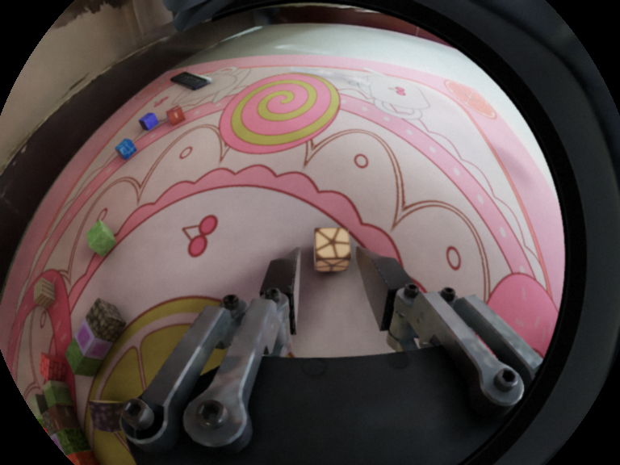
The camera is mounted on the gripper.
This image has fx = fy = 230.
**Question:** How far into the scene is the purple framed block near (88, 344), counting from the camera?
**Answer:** about 0.085 m

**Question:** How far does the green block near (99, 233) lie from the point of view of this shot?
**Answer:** about 0.131 m

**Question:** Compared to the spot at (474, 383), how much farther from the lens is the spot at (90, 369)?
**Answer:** about 0.056 m

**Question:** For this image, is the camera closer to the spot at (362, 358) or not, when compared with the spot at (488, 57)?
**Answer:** no

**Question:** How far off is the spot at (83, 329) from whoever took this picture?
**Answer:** about 0.089 m

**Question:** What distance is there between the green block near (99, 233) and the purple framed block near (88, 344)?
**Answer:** about 0.090 m

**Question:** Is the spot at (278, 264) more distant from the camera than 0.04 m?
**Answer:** yes

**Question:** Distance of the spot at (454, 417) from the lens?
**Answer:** about 0.027 m

